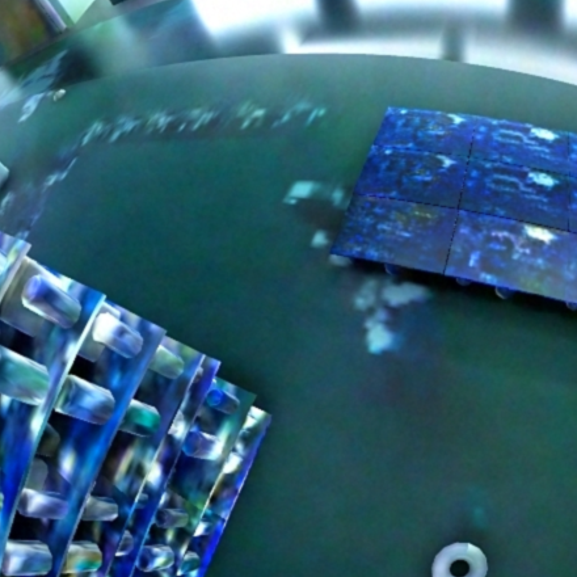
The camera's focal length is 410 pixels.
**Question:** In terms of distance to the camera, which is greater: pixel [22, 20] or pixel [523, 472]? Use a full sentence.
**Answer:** In this photo, of pixel [22, 20] and pixel [523, 472], the more distant one is pixel [22, 20].

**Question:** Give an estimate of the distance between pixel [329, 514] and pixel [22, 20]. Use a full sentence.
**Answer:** Going straight from pixel [329, 514] to pixel [22, 20] covers 1072 mm.

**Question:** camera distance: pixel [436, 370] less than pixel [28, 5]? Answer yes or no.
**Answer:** Yes

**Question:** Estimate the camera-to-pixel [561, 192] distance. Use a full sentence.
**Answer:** The distance between the lens and pixel [561, 192] is 121 mm.

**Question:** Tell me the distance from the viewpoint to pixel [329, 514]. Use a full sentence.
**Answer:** The range from the camera to pixel [329, 514] is 112 mm.

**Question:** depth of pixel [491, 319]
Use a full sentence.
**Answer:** Pixel [491, 319] appears at a camera distance of 123 mm.

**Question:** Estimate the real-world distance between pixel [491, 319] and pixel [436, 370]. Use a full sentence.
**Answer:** The Euclidean distance from pixel [491, 319] to pixel [436, 370] measures 26 mm.

